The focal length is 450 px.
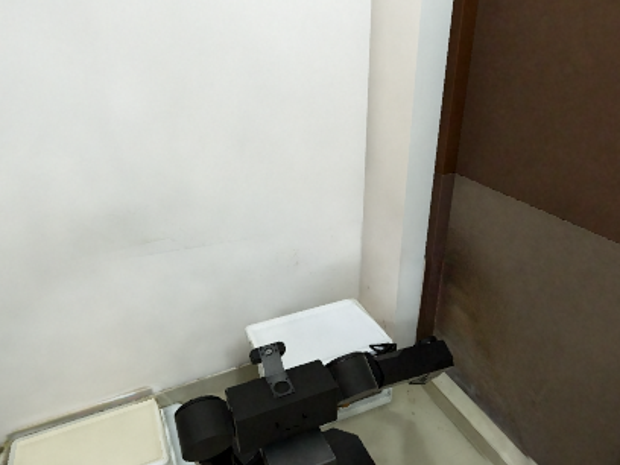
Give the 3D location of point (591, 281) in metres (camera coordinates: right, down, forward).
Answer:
(0.792, 0.138, 1.269)

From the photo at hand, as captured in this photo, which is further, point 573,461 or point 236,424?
point 573,461

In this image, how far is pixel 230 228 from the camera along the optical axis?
5.735 ft

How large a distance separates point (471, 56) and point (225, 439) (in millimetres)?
1370

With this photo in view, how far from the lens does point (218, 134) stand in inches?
62.03

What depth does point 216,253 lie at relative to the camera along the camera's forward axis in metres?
1.766

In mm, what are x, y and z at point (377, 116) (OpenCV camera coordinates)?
(259, -450, 1728)

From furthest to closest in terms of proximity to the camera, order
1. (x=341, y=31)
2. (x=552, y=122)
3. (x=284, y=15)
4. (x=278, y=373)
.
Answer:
(x=341, y=31)
(x=284, y=15)
(x=552, y=122)
(x=278, y=373)

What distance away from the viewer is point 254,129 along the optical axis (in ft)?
5.334

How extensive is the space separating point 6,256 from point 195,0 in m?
1.014

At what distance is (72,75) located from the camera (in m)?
1.317

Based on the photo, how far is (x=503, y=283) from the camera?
157.4 cm

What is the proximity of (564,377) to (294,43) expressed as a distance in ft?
4.646

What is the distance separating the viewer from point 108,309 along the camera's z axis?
1669 millimetres

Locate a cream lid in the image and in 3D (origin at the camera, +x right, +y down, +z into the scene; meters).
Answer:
(140, 436), at (-0.640, 0.770, 1.686)

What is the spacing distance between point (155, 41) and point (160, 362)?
1241 mm

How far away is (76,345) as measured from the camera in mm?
1674

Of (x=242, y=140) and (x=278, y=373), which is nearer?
(x=278, y=373)
